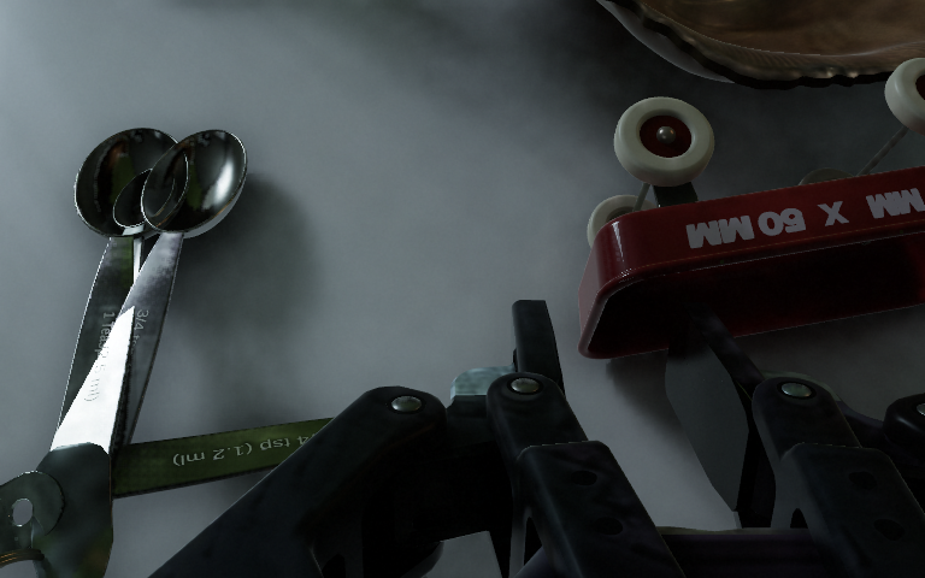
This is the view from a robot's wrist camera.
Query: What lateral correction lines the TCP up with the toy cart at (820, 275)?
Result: Right 6.2 cm.
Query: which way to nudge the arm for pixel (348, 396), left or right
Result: Left.
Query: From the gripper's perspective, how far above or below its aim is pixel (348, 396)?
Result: Down 2.5 cm.
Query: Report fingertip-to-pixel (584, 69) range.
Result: Roughly 12.7 cm.
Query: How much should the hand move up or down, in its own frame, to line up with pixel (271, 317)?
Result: Down 1.2 cm.
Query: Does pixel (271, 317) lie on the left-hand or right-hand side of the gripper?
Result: Left.
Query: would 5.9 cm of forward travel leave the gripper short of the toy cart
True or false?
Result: False.
